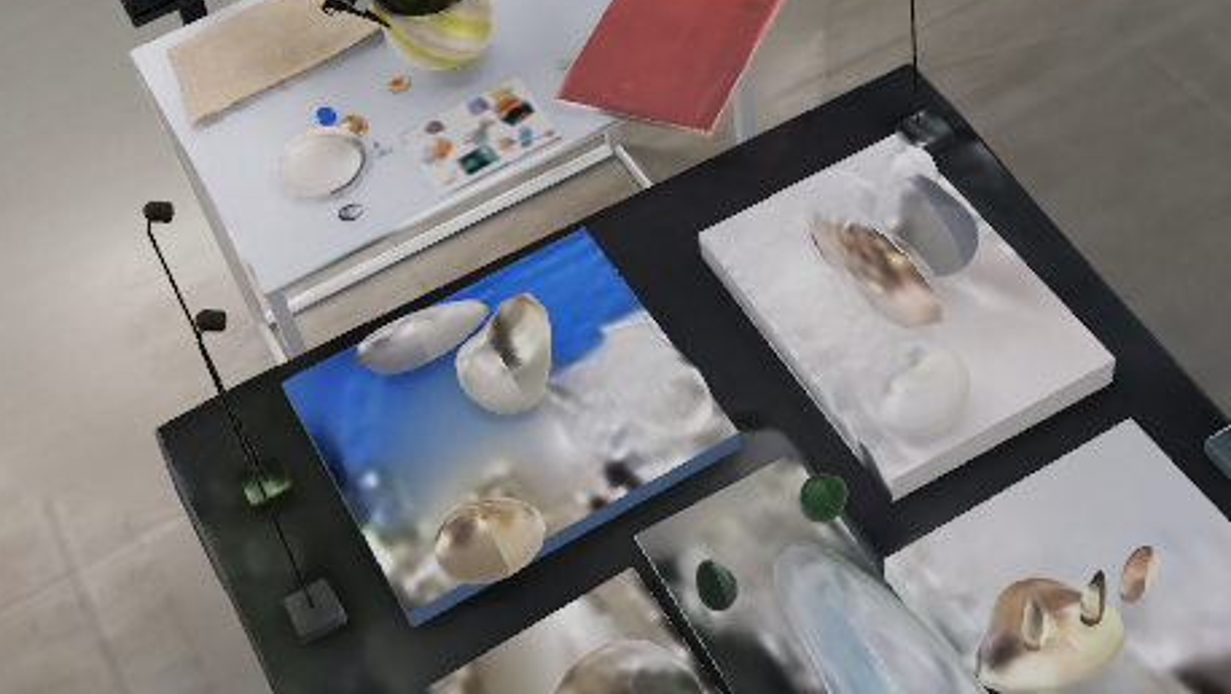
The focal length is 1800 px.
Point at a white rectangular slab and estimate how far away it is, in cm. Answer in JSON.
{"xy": [928, 324], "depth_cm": 227.6}
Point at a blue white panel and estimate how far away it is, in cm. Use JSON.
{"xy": [404, 423], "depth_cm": 242.8}
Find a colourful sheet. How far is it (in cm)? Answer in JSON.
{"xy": [460, 143], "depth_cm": 274.2}
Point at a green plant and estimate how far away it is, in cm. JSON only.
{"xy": [439, 12], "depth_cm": 267.4}
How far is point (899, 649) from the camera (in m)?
2.118
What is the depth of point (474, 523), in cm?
221.7
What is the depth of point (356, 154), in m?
2.756
